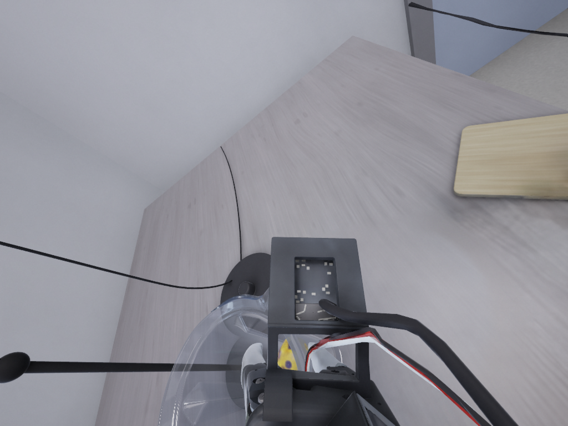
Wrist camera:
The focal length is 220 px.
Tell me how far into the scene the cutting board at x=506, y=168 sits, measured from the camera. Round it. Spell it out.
Thirty-five centimetres

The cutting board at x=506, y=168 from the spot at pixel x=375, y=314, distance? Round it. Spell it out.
Forty-two centimetres

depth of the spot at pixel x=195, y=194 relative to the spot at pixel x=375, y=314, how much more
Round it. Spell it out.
Eighty-one centimetres

